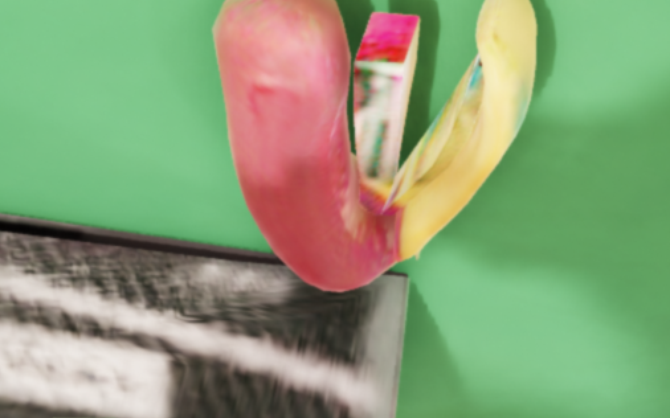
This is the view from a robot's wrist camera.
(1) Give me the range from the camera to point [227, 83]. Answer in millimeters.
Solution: 217 mm
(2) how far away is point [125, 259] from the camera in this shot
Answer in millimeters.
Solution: 266 mm
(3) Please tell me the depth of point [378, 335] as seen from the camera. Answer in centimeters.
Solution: 26.8 cm
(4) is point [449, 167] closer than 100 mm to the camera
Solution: no
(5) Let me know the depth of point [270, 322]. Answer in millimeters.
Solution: 265 mm
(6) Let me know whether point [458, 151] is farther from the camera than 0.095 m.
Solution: yes
